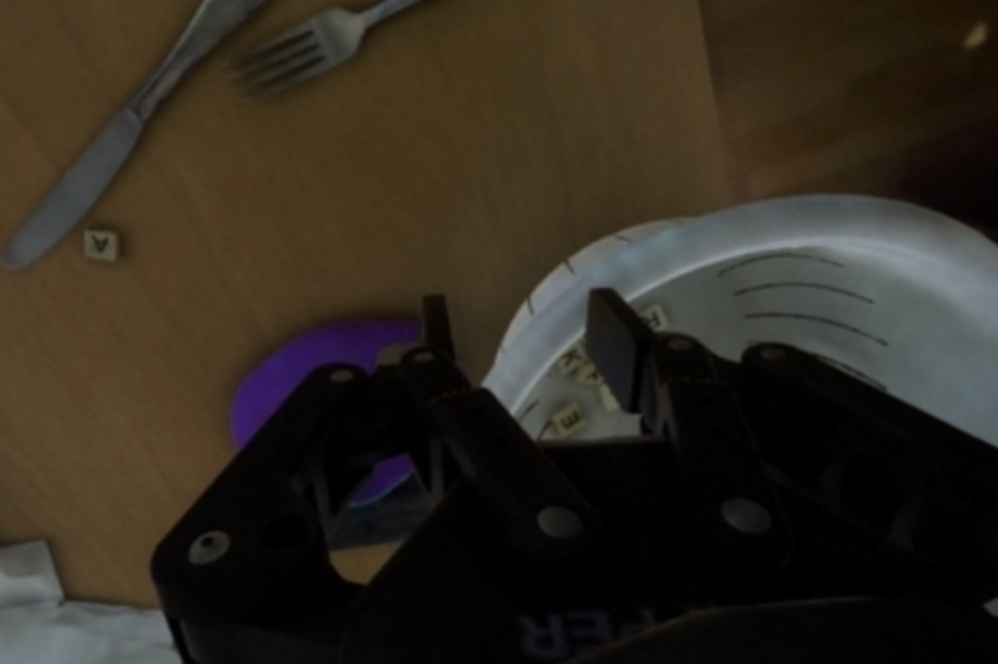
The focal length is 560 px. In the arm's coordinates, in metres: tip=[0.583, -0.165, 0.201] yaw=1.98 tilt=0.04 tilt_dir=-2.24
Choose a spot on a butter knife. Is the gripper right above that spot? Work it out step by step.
Butter knife: at (64, 206)
Spot straight below the gripper: (465, 200)
Offset right in the image ≈ -0.243 m
Offset up in the image ≈ 0.004 m
Image right, in the arm's axes = (cos(yaw), sin(yaw)) = (cos(1.98), sin(1.98)) = (-0.398, 0.917)
Image up, in the arm's axes = (-sin(yaw), cos(yaw)) = (-0.917, -0.398)
Move = offset right * image right + offset up * image up = -0.243 * (-0.398, 0.917) + 0.004 * (-0.917, -0.398) = (0.093, -0.224) m
Target = tip + move = (0.583, -0.165) + (0.093, -0.224) = (0.676, -0.389) m
Length of the move = sqrt(0.093^2 + (-0.224)^2) = 0.243 m
Lined up (within 0.02 m)? 0.243 >= 0.02, so no
